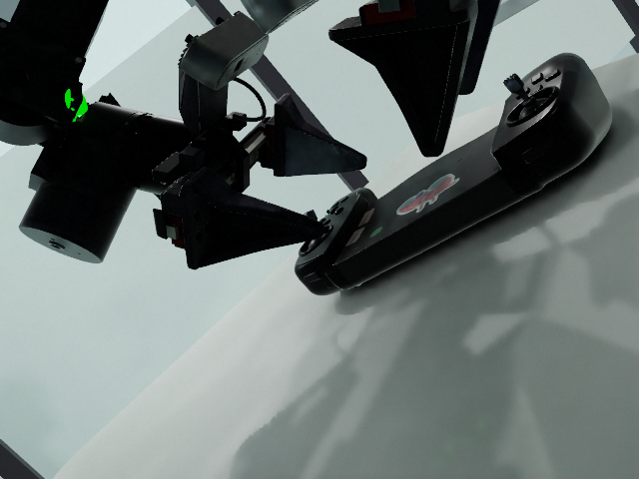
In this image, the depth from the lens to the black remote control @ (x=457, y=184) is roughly 13.8 inches.
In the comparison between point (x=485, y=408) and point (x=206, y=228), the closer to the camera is point (x=485, y=408).
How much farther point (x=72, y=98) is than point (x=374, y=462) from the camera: 7.2 inches.
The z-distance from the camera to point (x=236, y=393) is 16.4 inches.
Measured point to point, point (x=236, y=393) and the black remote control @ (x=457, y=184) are 8.1 inches apart.
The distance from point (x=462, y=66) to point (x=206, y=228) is 7.5 inches.
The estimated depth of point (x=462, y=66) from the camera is 10.7 inches.
